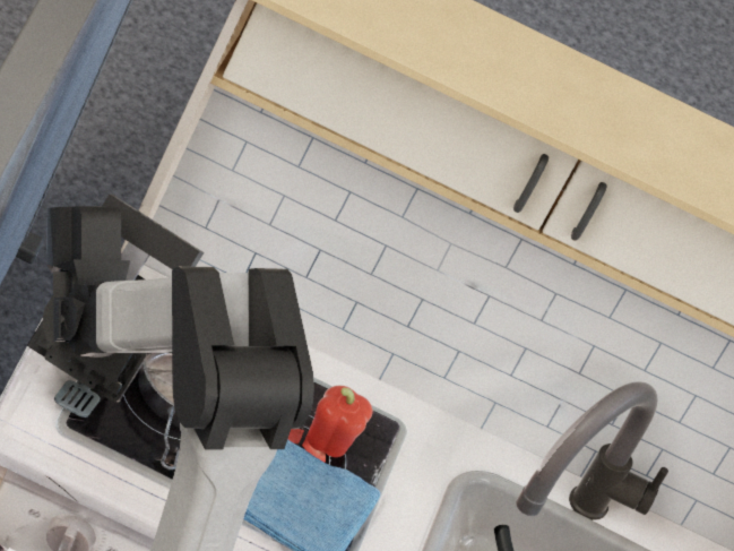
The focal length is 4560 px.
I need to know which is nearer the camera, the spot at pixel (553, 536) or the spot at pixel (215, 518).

The spot at pixel (215, 518).

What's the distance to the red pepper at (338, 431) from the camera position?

3.92 metres.

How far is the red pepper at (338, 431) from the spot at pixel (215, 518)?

0.46 metres.

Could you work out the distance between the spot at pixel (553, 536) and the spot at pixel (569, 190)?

0.40 metres.

